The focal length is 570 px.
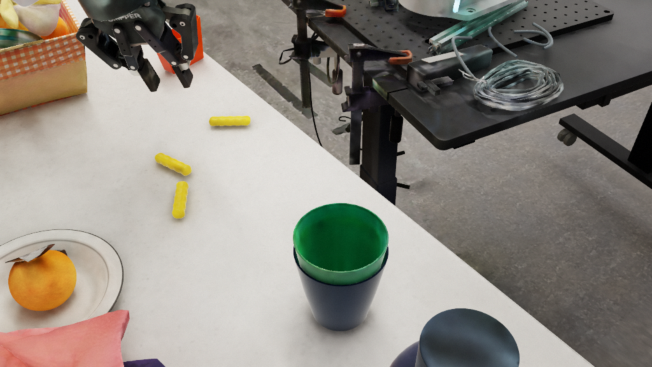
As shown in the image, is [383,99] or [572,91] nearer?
[572,91]

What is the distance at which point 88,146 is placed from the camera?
72.5cm

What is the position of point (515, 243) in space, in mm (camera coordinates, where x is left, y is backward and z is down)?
(-583, -1757, 185)

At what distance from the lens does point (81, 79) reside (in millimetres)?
794

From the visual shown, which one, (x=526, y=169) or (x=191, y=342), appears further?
(x=526, y=169)

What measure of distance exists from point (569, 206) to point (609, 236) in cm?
15.7

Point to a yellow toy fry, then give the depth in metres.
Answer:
(177, 209), 0.618 metres

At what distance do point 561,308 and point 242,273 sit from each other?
1274 mm

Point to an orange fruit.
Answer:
(41,291)

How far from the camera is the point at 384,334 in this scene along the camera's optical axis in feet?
1.672

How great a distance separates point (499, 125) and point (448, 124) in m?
0.076

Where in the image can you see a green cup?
[331, 244]

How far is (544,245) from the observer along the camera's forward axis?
174.8 cm

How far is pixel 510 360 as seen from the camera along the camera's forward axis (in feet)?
0.794

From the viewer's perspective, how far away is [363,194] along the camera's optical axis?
0.648 meters

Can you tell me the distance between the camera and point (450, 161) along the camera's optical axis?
6.765 feet

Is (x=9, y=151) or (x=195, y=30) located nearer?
(x=195, y=30)

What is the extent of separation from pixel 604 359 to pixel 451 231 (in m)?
0.554

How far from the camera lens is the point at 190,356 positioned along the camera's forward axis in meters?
0.496

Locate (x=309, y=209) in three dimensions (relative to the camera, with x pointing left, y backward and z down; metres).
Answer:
(0.019, -0.631, 0.029)
